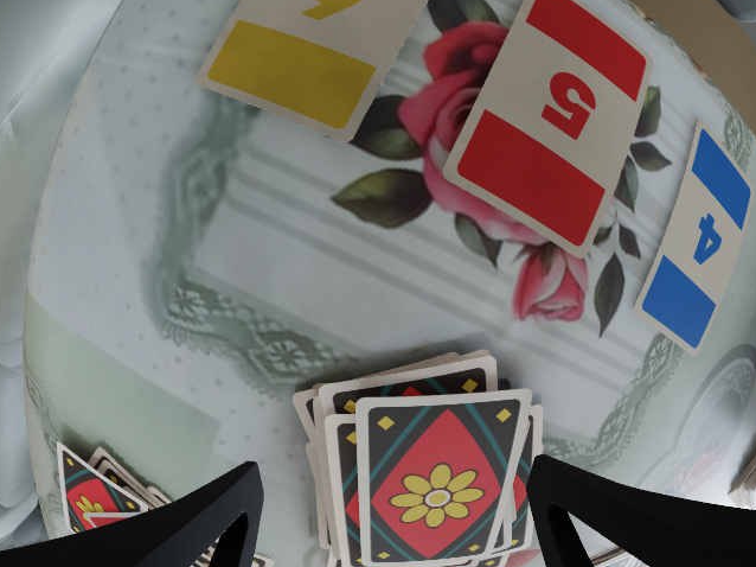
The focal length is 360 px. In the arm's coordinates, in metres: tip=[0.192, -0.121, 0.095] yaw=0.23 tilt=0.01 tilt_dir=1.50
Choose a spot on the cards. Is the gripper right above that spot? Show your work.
Cards: at (79, 494)
Where the gripper would land: (395, 451)
Gap right in the picture ≈ -0.153 m
Gap up in the picture ≈ -0.056 m
Picture right, in the arm's axes = (cos(yaw), sin(yaw)) = (cos(0.23), sin(0.23)) = (0.974, 0.228)
Picture up, in the arm's axes = (-sin(yaw), cos(yaw)) = (-0.228, 0.974)
Move = gap right × picture right + gap up × picture up = -0.153 × (0.974, 0.228) + (-0.056) × (-0.228, 0.974) = (-0.136, -0.089) m
New position = tip + move = (0.192, -0.121) + (-0.136, -0.089) = (0.056, -0.210) m
Length of the move = √((-0.136)² + (-0.089)²) = 0.163 m
Lined up (within 0.02 m)? 0.163 ≥ 0.02, so no
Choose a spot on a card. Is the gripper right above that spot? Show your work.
Card: at (567, 67)
Where the gripper would land: (395, 451)
Gap right in the picture ≈ 0.055 m
Gap up in the picture ≈ 0.121 m
Picture right, in the arm's axes = (cos(yaw), sin(yaw)) = (cos(0.23), sin(0.23)) = (0.974, 0.228)
Picture up, in the arm's axes = (-sin(yaw), cos(yaw)) = (-0.228, 0.974)
Move = gap right × picture right + gap up × picture up = 0.055 × (0.974, 0.228) + 0.121 × (-0.228, 0.974) = (0.026, 0.130) m
New position = tip + move = (0.192, -0.121) + (0.026, 0.130) = (0.218, 0.009) m
Length of the move = √(0.026² + 0.130²) = 0.133 m
Lined up (within 0.02 m)? 0.133 ≥ 0.02, so no
